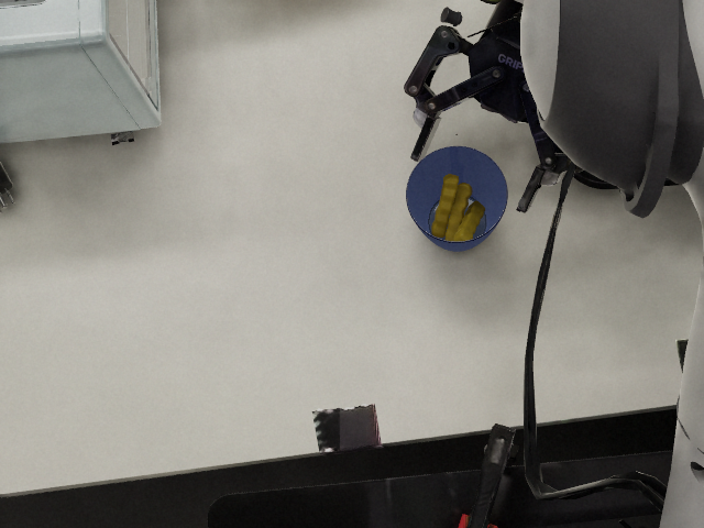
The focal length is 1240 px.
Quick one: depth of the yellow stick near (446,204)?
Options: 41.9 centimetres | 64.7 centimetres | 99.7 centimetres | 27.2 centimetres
99.7 centimetres
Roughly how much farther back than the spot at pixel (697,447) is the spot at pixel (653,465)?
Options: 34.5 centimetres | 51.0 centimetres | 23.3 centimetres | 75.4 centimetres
51.0 centimetres
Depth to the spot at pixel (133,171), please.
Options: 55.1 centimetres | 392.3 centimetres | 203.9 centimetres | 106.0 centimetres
106.0 centimetres
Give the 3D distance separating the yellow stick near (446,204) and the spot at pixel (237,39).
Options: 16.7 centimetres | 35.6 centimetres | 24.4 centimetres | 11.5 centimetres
24.4 centimetres
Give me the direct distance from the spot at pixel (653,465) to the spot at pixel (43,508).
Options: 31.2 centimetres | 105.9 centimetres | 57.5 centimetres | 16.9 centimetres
105.9 centimetres
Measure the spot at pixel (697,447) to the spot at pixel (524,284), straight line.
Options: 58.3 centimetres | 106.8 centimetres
58.3 centimetres
